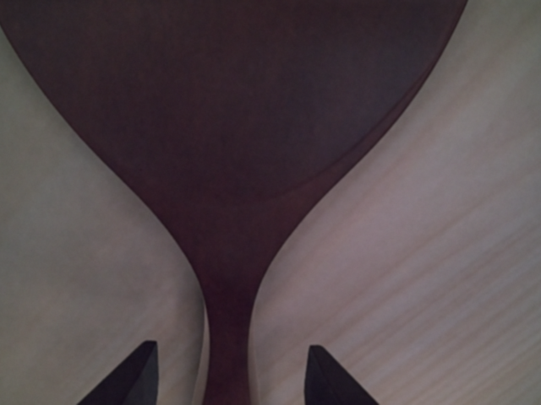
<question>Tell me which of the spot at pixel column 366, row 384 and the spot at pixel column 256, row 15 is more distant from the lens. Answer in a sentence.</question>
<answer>Comparing the spot at pixel column 366, row 384 with the spot at pixel column 256, row 15, the object at greater depth is the spot at pixel column 366, row 384.</answer>
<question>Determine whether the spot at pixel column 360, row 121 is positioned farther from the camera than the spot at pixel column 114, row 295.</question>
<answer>No</answer>
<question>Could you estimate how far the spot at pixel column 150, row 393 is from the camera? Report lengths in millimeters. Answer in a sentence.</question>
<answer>The distance from the camera to the spot at pixel column 150, row 393 is 100 millimeters.</answer>
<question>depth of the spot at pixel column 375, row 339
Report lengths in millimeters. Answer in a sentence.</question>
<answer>The camera is separated from the spot at pixel column 375, row 339 by 144 millimeters.</answer>
